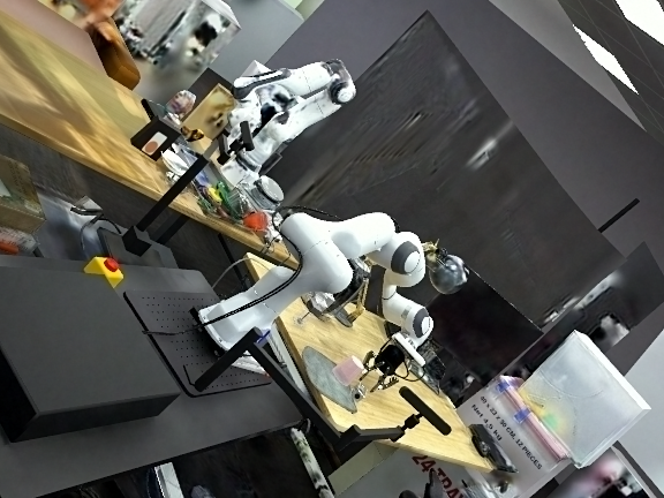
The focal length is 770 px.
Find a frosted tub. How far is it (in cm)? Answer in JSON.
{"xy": [573, 378], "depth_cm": 317.0}
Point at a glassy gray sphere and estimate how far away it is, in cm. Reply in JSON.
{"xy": [444, 277], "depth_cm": 281.1}
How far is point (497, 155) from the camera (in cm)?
373.0
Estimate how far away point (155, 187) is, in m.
2.792
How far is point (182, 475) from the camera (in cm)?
284.3
